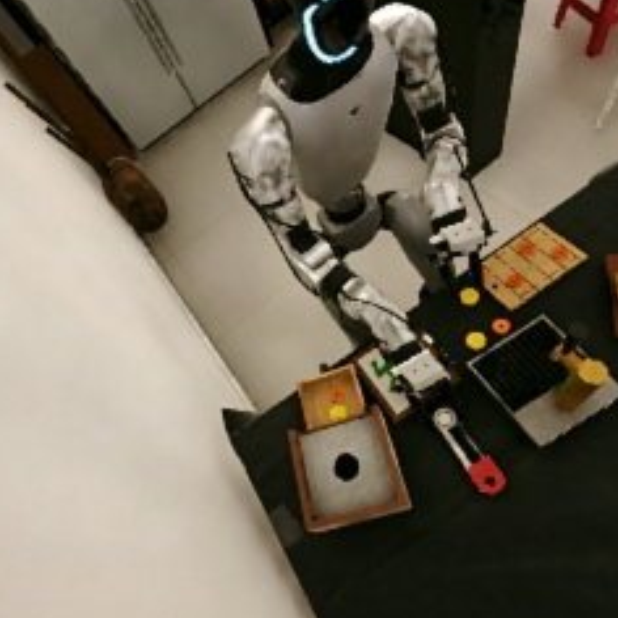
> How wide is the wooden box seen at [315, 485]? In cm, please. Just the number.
14.5
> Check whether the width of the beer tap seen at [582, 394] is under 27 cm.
yes
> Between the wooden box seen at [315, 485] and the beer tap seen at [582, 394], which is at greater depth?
wooden box
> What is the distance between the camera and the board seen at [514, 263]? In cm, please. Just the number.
73.1
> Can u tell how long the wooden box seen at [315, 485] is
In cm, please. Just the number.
26.0
